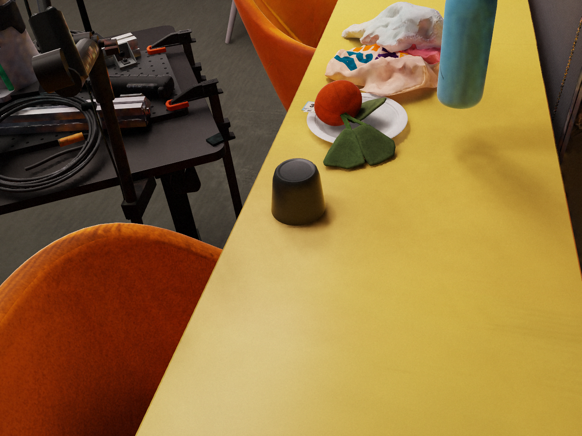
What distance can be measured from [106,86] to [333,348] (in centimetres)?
46.8

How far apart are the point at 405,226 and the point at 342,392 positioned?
0.892ft

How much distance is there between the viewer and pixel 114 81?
41.22 inches

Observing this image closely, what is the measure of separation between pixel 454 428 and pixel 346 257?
25.5 cm

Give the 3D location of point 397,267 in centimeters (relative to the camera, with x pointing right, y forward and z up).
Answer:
(13.6, 70.0, -6.4)

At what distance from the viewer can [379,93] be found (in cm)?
98.8

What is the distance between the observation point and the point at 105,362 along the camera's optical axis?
733mm

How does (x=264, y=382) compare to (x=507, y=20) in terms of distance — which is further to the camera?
(x=507, y=20)

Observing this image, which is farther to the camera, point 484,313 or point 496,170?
point 496,170

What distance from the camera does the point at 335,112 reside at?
0.909m

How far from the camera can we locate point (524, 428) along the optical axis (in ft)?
1.745

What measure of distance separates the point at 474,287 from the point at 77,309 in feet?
1.640

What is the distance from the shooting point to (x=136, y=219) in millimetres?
880

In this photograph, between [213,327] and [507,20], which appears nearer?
[213,327]

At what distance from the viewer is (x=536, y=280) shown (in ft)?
2.193

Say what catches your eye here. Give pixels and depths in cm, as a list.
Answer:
- light blue bottle (471, 27): 74.6 cm
- white cloth (426, 26): 101.3 cm
- dark grey cup (290, 192): 74.1 cm

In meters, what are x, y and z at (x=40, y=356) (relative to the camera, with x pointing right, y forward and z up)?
(-0.293, 0.639, -0.162)

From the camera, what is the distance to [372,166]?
0.865 metres
